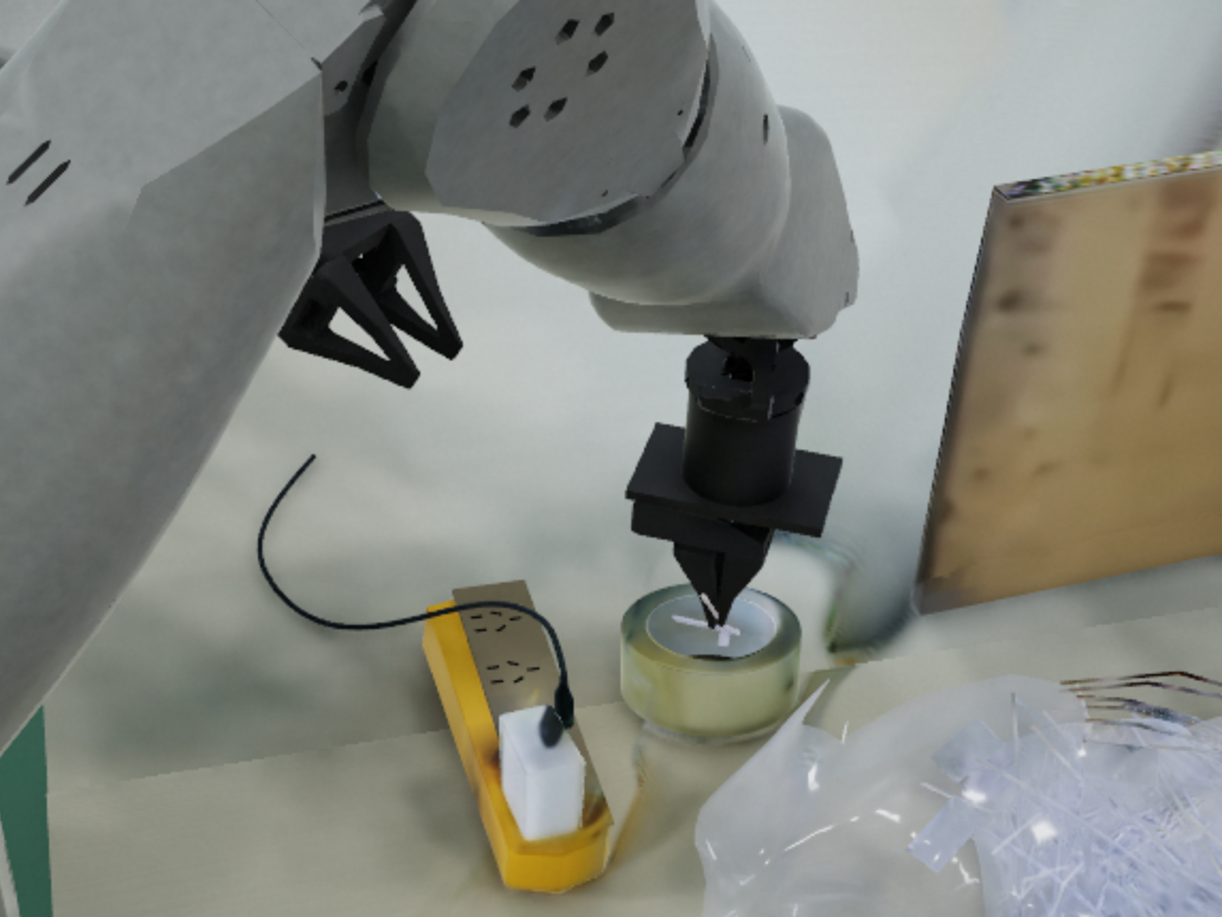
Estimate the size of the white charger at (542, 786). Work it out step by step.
Physical span ≈ 6.7 cm
Edges: (538, 705), (546, 837)
Apparent span = √((546 − 538)² + (837 − 705)²) = 132 px
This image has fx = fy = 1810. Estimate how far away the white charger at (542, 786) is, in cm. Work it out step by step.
Depth = focal length × physical span ÷ apparent span = 1810 × 6.7 ÷ 132 = 91.9 cm
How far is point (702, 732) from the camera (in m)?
1.02
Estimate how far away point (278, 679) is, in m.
1.07
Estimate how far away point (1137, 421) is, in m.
1.09
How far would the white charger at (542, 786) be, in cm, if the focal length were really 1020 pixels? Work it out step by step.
Depth = focal length × physical span ÷ apparent span = 1020 × 6.7 ÷ 132 = 51.8 cm
